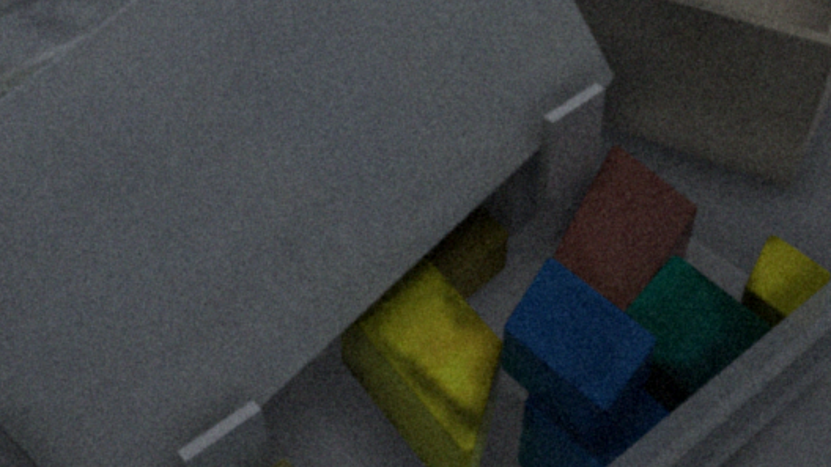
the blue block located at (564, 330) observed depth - 30.0 centimetres
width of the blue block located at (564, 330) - 3.8 centimetres
